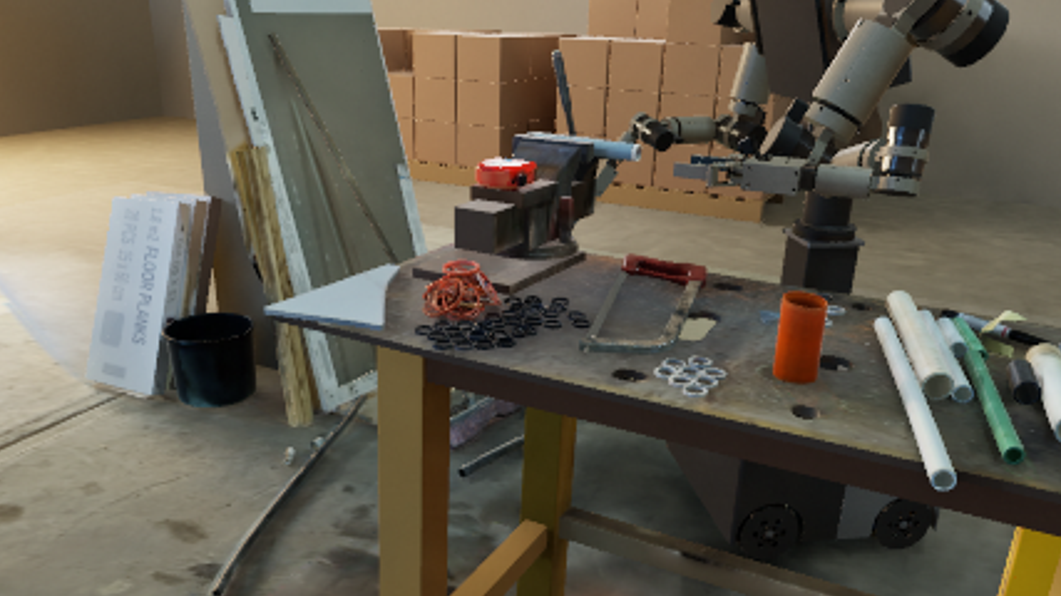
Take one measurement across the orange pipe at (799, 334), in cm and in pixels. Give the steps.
Real size ~ 10.1 cm
Endpoints: (793, 382), (806, 293)
Size in the image = sqrt((806 - 793)**2 + (382 - 293)**2) = 90 px
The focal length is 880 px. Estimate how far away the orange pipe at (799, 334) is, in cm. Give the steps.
Distance from the camera = focal length * real size / size in the image = 880 * 10.1 / 90 = 98.8 cm
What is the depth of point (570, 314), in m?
1.167
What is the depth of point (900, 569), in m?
1.985
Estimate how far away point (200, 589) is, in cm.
187.8
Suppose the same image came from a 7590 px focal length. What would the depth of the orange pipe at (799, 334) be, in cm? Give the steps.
Distance from the camera = focal length * real size / size in the image = 7590 * 10.1 / 90 = 851.8 cm
